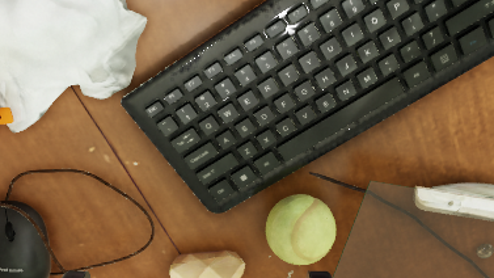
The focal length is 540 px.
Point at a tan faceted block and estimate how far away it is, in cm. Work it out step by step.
Position in the image: (194, 274)
Opposite edges: (169, 271), (244, 264)
Apparent size = √((244 - 169)² + (271 - 264)²) = 75 px
True size ≈ 7.3 cm
Distance from the camera = focal length · true size / apparent size = 540 · 7.3 / 75 = 52.6 cm
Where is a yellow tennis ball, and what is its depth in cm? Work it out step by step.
Position in the image: (305, 236)
Opposite edges: (300, 194), (300, 264)
Apparent size = 264 - 194 = 70 px
True size ≈ 6.3 cm
Distance from the camera = focal length · true size / apparent size = 540 · 6.3 / 70 = 48.6 cm
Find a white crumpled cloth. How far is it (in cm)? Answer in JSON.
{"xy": [38, 12], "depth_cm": 41.0}
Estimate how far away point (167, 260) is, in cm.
54.1
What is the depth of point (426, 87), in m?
0.446
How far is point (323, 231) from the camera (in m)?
0.463
